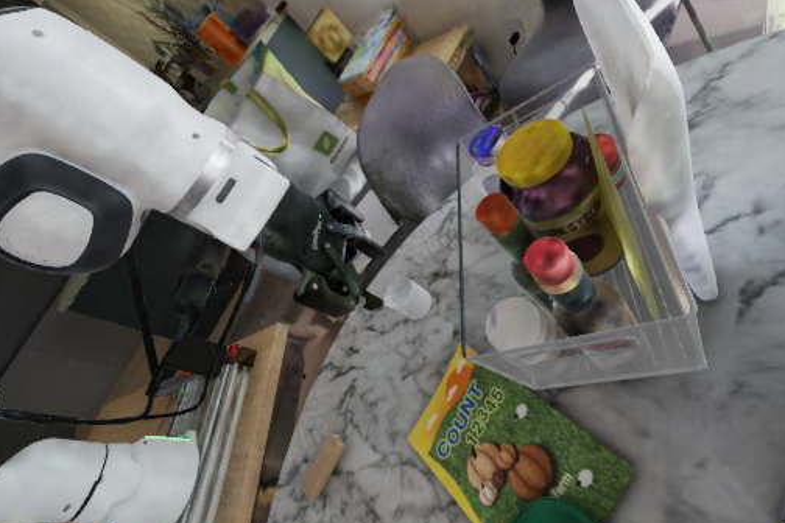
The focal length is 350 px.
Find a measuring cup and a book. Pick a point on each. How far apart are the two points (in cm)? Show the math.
Measuring cup: pixel (411, 301), depth ≈ 45.5 cm
Book: pixel (533, 447), depth ≈ 31.6 cm
Difference in the image plane ≈ 16.3 cm
Depth difference = 45.5 − 31.6 = 13.9 cm
Distance = √(difference in the image plane² + depth difference²) = √(16.3² + 13.9²) = 21.4 cm
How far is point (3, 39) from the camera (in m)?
0.19
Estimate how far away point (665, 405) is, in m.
0.28
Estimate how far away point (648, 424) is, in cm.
28.1
